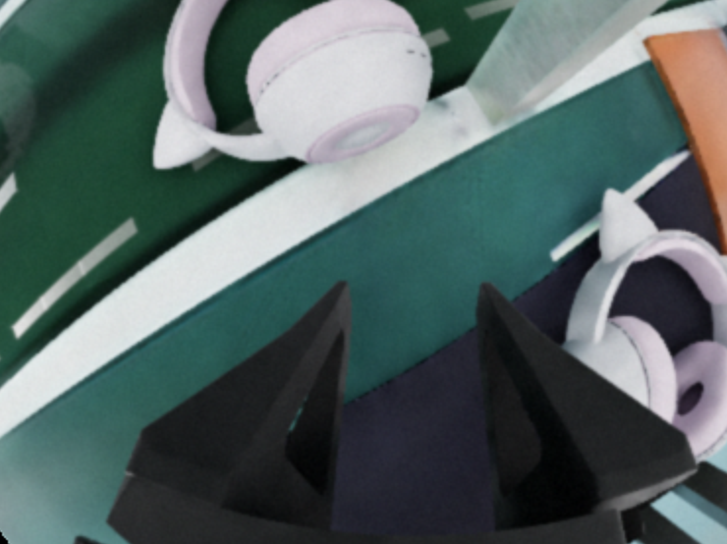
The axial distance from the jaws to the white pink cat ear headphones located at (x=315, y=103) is 0.071 m.
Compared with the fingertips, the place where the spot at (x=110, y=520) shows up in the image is lower.
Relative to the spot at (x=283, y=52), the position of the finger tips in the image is lower.
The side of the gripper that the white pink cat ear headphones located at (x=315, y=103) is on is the left.
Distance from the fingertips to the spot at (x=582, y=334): 0.129 m.
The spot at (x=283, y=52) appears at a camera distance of 0.142 m.
